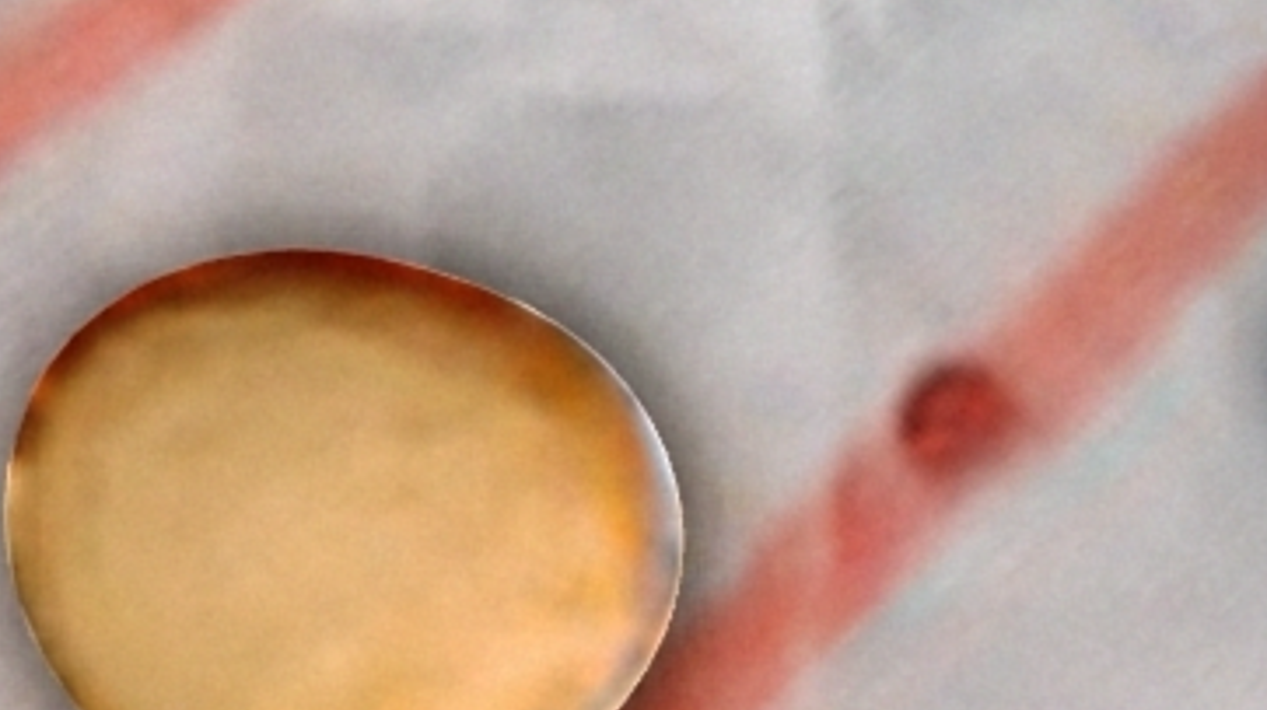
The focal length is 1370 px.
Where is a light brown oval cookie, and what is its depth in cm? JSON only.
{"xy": [250, 547], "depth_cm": 8.6}
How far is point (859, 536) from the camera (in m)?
0.097
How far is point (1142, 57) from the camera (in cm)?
10.6
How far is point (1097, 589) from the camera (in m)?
0.097
